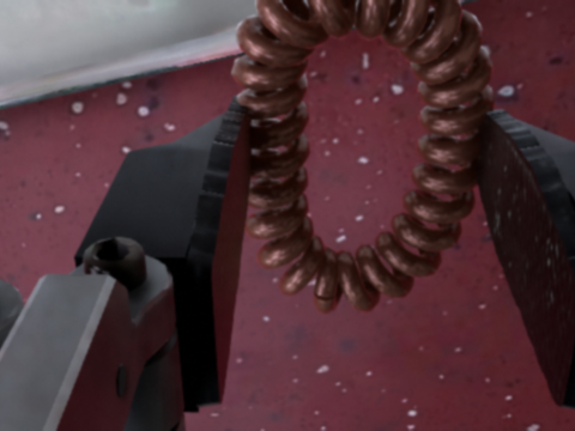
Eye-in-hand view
Of the brown spiral hair tie at <267, 49> and the point at <399, 292>, the lower depth value goes to the brown spiral hair tie at <267, 49>.
Along the camera's viewing axis, the point at <231, 236> is 10 centimetres out.
In terms of distance to the camera, between the point at <237, 98> and the point at <200, 188> the larger belongs to the point at <237, 98>.
In this image, the depth of the point at <424, 174> is roughly 13 centimetres.
Along the camera's viewing axis, the point at <554, 230> is 9 centimetres out.
The point at <182, 418> is at a depth of 8 centimetres.
